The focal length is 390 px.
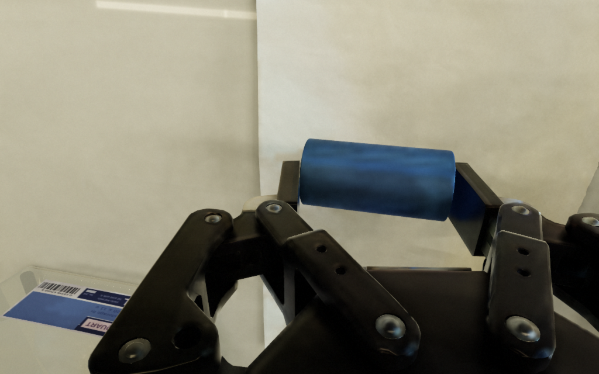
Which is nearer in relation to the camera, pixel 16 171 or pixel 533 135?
pixel 533 135

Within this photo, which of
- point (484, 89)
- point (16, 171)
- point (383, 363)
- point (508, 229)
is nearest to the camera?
point (383, 363)

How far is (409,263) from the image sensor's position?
0.257 m

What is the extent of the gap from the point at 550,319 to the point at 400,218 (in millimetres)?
164

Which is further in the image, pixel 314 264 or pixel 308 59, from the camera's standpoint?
pixel 308 59

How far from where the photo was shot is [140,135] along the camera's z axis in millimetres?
238

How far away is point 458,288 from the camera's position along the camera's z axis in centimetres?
9.3

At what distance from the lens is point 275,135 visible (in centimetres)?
21.1

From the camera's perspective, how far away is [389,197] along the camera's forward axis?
14.8 centimetres

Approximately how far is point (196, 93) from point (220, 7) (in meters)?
0.049

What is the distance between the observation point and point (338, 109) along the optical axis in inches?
8.14

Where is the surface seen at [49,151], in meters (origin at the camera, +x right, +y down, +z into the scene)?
(-0.165, -0.024, 0.255)

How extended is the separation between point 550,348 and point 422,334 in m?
0.023

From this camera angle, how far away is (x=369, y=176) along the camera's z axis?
148 millimetres

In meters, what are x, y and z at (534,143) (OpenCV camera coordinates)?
(0.122, -0.023, 0.200)

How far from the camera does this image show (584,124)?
0.624 feet

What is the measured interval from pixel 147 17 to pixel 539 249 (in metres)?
0.203
